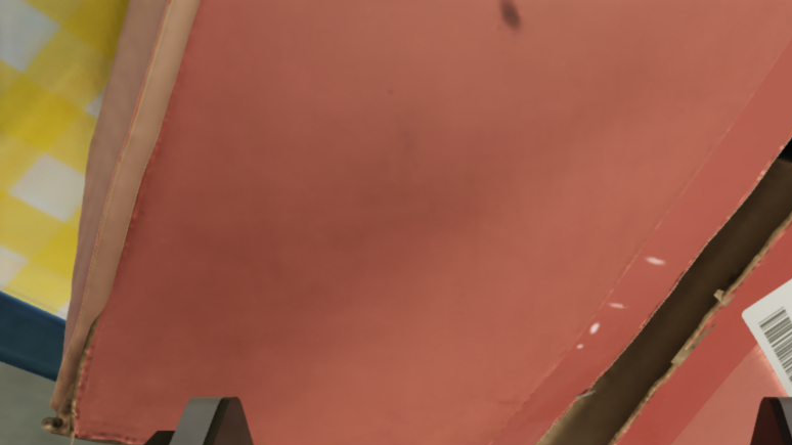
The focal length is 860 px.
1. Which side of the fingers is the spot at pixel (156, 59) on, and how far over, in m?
0.079 meters to the left, approximately.
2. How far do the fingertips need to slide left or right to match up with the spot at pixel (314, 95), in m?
0.046 meters to the left, approximately.
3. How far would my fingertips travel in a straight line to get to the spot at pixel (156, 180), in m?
Estimated at 0.120 meters.
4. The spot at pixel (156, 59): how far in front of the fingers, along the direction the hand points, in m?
Approx. 0.080 meters.
